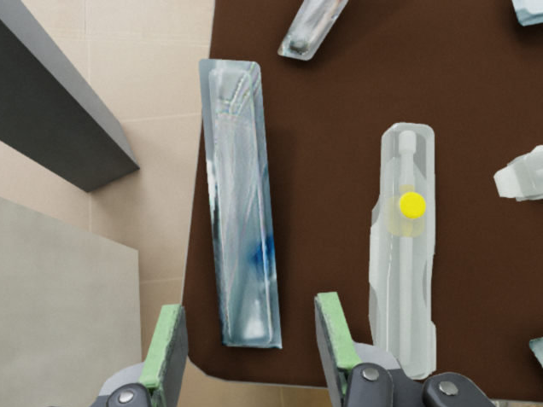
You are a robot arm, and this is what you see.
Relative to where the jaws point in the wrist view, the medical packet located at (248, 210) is 3.6 cm up.
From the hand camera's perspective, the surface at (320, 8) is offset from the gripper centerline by 11.8 cm up.
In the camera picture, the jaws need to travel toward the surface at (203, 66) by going up.
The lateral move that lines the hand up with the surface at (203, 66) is 1.9 cm left.
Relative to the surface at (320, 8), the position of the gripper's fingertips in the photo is lower.
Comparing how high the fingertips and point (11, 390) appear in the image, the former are higher.
